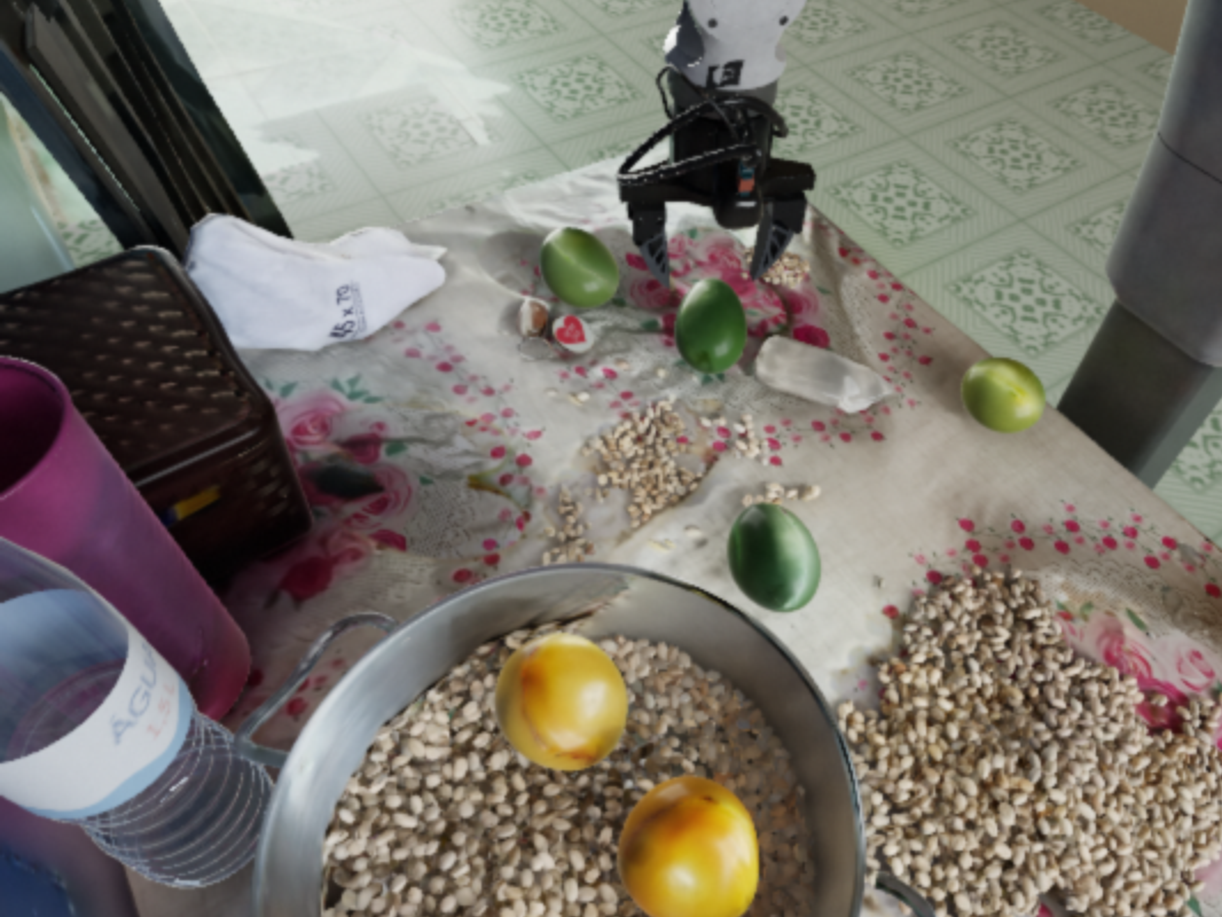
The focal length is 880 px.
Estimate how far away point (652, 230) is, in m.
0.67
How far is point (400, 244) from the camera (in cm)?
77.4
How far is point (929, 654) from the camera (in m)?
0.62
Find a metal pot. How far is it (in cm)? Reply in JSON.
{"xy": [287, 913], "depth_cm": 41.4}
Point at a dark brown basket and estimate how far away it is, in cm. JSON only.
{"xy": [205, 530], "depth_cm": 57.8}
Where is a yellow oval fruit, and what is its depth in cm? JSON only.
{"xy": [572, 698], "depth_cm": 46.0}
